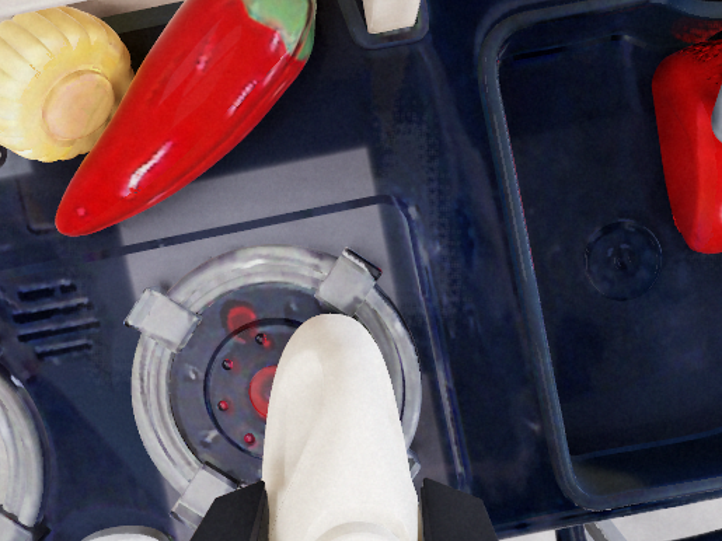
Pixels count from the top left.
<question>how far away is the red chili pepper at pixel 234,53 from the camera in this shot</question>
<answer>169 mm</answer>
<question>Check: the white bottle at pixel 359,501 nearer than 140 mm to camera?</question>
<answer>yes</answer>
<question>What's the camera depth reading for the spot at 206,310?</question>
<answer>201 mm</answer>
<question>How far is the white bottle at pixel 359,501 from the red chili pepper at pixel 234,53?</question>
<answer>107 mm</answer>
